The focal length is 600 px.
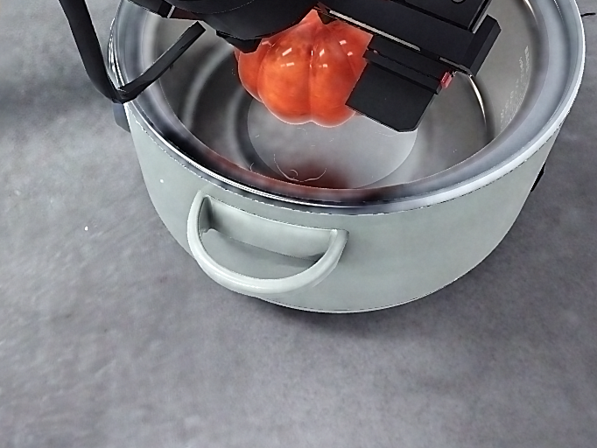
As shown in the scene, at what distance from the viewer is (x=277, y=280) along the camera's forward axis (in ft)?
0.81

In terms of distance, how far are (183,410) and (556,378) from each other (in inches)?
8.30

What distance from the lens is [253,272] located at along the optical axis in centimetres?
31.2

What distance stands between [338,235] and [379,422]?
13.4cm

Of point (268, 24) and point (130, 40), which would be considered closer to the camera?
point (268, 24)

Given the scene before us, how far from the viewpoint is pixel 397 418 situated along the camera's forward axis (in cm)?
34.1

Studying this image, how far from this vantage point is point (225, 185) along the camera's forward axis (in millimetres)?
255

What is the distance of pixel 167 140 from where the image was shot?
0.867 feet

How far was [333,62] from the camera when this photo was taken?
260mm

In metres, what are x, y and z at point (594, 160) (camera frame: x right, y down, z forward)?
(0.202, -0.044, 0.425)

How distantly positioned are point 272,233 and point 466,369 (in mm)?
158

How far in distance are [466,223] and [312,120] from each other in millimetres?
86

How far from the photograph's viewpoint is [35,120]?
0.44 meters

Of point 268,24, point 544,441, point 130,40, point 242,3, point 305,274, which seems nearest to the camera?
point 242,3

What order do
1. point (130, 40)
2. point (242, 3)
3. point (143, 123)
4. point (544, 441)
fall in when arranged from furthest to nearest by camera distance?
point (544, 441) > point (130, 40) > point (143, 123) > point (242, 3)

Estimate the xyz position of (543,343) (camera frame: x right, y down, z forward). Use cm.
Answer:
(14.1, 6.9, 36.2)

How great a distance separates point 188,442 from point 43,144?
24.2cm

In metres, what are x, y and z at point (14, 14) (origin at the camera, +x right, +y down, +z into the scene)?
(-0.250, -0.184, 0.499)

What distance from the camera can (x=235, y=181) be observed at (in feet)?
0.83

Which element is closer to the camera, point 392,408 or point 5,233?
point 392,408

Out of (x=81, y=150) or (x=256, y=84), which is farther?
(x=81, y=150)

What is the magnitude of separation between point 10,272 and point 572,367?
0.35 m

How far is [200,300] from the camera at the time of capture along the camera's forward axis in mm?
373
